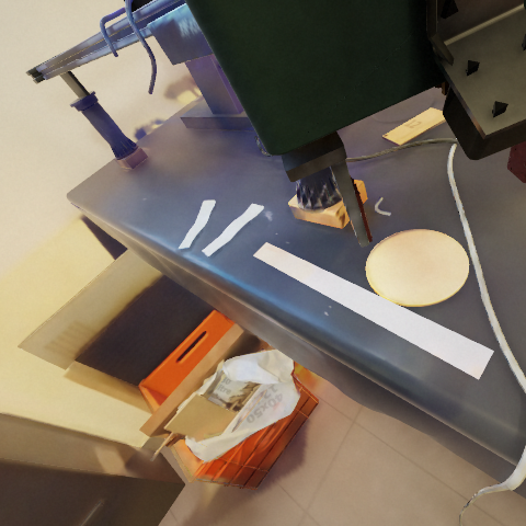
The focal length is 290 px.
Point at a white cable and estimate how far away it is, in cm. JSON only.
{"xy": [523, 466], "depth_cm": 13.1}
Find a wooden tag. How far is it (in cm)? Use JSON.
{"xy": [424, 117], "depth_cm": 34.3}
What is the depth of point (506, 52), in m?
0.085
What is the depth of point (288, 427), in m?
0.880
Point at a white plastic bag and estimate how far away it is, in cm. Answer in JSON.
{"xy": [193, 424], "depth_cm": 61.0}
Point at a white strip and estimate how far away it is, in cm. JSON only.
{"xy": [471, 354], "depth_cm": 17.0}
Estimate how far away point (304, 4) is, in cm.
8.0
